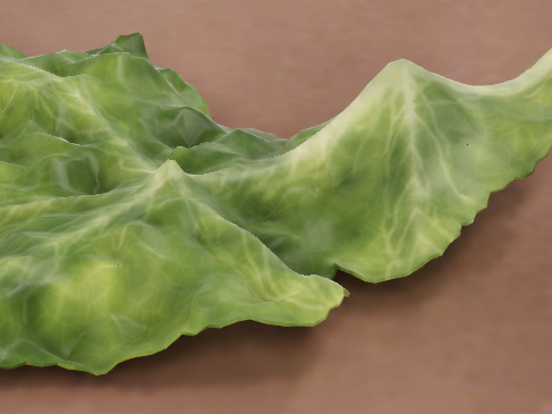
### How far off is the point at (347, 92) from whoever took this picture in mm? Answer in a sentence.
The point at (347, 92) has a depth from the camera of 495 mm.

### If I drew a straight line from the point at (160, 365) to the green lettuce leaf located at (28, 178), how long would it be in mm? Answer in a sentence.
The actual distance between the point at (160, 365) and the green lettuce leaf located at (28, 178) is close to 53 mm.

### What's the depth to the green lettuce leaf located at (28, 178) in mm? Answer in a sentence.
Judging by eye, the green lettuce leaf located at (28, 178) is 431 mm from the camera.

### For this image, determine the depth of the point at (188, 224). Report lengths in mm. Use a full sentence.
The camera's distance to the point at (188, 224) comes out to 411 mm.

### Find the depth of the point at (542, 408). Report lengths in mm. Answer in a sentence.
The image puts the point at (542, 408) at a depth of 399 mm.

